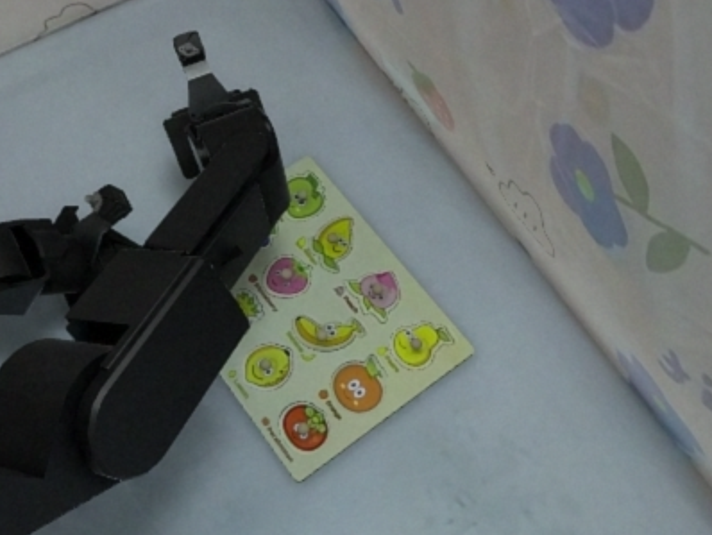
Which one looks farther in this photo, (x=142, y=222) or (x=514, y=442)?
(x=142, y=222)

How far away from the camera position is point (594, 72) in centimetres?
55.2

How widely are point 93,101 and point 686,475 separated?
0.771 meters

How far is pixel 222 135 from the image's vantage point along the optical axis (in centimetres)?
78.7

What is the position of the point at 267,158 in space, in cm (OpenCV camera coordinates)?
(-7.6, -9.4, 75.2)

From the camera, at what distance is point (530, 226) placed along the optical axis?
2.761 feet

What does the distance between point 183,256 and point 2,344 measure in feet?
1.166

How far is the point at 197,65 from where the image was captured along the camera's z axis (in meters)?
0.871

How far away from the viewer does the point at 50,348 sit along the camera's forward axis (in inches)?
24.79

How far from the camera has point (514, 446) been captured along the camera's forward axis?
2.810ft

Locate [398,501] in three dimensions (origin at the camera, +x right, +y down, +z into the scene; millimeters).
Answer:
(40, 223, 834)

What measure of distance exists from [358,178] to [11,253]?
38.4 cm

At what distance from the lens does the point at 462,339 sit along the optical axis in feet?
2.941

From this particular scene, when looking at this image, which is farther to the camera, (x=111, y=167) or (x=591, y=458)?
(x=111, y=167)

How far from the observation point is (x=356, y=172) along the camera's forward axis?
0.991 m

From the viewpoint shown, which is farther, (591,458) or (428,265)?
(428,265)

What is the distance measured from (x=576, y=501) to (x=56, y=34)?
81.4 centimetres
